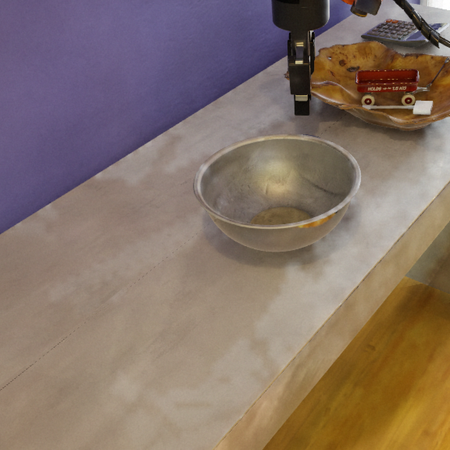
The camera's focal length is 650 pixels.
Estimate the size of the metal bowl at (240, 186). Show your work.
True size ≈ 18.7 cm
Edges: (193, 192), (356, 192)
Size in pixels = 356 - 193 = 163 px
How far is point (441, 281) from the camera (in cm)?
176.6
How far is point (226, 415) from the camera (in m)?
0.61
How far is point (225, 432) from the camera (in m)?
0.59
